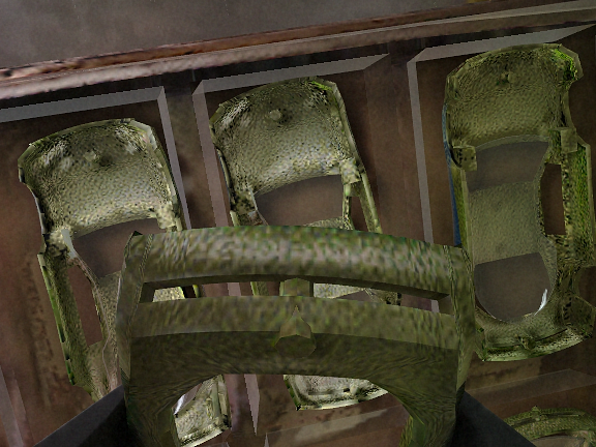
How distant is pixel <524, 344> from the green toy car shell at pixel <532, 296>?
2.1 cm
In this picture, how far from the camera is pixel <360, 174>?
(1) 51.2 cm
(2) 23.5 cm
2
Could you work out the distance between pixel <228, 56> and pixel <151, 245>?
(1) 6.9 cm
(2) 13.0 cm
(3) 45.9 cm
(4) 24.4 cm
2
Checking: how far is the green toy car shell at pixel <532, 296> from my camera right now?
(1) 26.7 cm
(2) 41.9 cm
(3) 65.7 cm
(4) 103.0 cm
1
Length of the straight line joining pixel <360, 174> and pixel <183, 308>?
(1) 36.8 cm
(2) 16.5 cm
(3) 24.7 cm
(4) 55.0 cm
2
Is pixel <183, 308> nearer the camera than pixel <228, 56> is?
(1) Yes
(2) No
1
Depth estimate for pixel <151, 245>, please.
(1) 40.4 cm
(2) 24.0 cm
(3) 14.2 cm
(4) 8.4 cm
4
